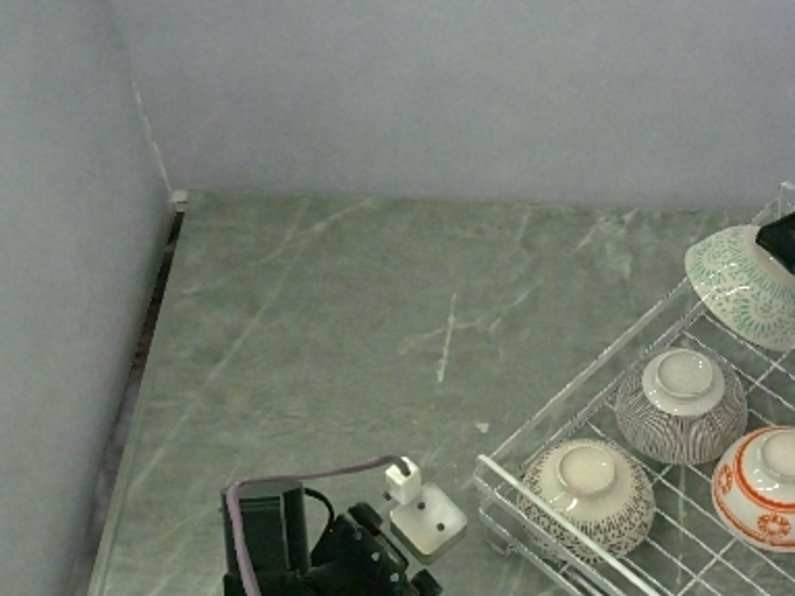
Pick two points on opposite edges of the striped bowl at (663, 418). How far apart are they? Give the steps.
Actual span ~ 10.7 cm
Edge pixels: (638, 450), (725, 363)
Span in pixels = sqrt((725 - 638)**2 + (450 - 363)**2) = 123 px
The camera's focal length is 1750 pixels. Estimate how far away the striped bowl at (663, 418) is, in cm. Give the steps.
Depth = focal length * actual span / span in pixels = 1750 * 10.7 / 123 = 152.2 cm
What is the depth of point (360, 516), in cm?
126.3
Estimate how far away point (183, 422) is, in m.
1.677
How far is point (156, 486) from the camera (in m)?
1.639
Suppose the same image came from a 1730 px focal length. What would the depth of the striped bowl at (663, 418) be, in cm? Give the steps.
Depth = focal length * actual span / span in pixels = 1730 * 10.7 / 123 = 150.5 cm
